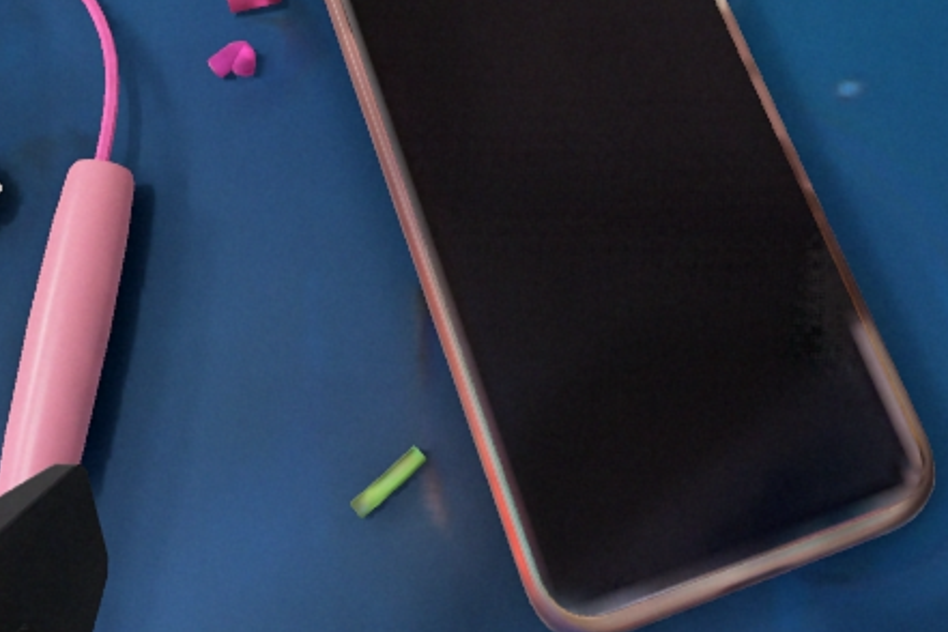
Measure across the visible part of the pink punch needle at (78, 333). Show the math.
Real size ≈ 1.3 cm
Endpoints: (28, 323), (107, 339)
Size in pixels = √((107 - 28)² + (339 - 323)²) = 81 px
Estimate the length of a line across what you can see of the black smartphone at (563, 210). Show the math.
Real size ≈ 7.9 cm
Endpoints: (412, 262), (788, 134)
Size in pixels = √((788 - 412)² + (262 - 134)²) = 397 px
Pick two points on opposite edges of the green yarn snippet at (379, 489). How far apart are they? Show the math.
Real size ≈ 1.5 cm
Endpoints: (355, 511), (421, 452)
Size in pixels = √((421 - 355)² + (511 - 452)²) = 89 px
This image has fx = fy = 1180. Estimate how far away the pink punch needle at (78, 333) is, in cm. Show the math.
Depth = focal length · real size / size in pixels = 1180 · 1.3 / 81 = 18.9 cm
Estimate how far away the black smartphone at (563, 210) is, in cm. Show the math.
Depth = focal length · real size / size in pixels = 1180 · 7.9 / 397 = 23.5 cm
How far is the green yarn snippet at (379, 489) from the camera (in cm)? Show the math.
Depth = focal length · real size / size in pixels = 1180 · 1.5 / 89 = 19.9 cm
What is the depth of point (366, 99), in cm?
22.6
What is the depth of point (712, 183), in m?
0.229
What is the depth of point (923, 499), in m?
0.211
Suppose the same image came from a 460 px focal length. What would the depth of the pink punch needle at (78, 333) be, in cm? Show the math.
Depth = focal length · real size / size in pixels = 460 · 1.3 / 81 = 7.4 cm
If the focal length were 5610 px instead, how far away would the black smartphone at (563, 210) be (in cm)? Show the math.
Depth = focal length · real size / size in pixels = 5610 · 7.9 / 397 = 111.6 cm
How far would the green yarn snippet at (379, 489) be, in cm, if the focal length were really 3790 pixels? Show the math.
Depth = focal length · real size / size in pixels = 3790 · 1.5 / 89 = 63.9 cm
